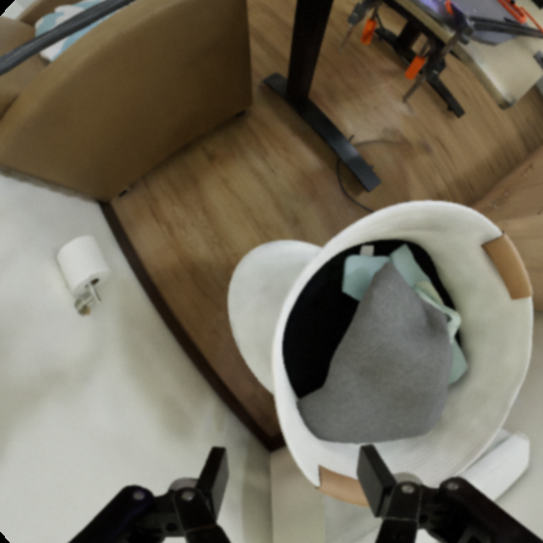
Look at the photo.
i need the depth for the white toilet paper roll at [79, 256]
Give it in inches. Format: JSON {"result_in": 19.4}
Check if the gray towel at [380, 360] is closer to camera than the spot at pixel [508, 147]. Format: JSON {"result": true}
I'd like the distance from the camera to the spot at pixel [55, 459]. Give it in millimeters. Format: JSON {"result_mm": 237}
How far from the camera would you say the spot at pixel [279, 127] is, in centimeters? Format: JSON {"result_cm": 99.7}
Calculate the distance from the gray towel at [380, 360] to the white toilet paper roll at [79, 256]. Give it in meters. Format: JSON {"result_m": 0.631}
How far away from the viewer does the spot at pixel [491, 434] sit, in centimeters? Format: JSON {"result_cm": 25.3}
